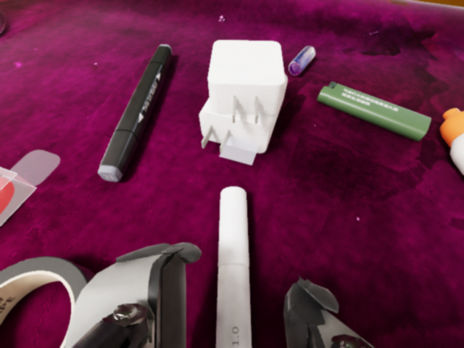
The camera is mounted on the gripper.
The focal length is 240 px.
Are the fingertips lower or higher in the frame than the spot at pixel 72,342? The fingertips are higher in the frame.
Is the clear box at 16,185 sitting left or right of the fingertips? Confirmed: left.
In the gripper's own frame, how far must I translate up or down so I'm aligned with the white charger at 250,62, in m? Go 0.123 metres up.
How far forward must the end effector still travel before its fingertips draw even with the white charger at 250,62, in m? 0.037 metres.
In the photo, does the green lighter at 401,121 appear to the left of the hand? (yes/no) no
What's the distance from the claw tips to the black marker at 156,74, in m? The gap is 0.179 metres.
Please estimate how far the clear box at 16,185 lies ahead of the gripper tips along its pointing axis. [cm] 3.5 centimetres or so.
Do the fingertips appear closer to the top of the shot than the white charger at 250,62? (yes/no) No.
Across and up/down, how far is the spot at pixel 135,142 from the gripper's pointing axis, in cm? It's 7.0 centimetres left and 7.8 centimetres up in the gripper's frame.
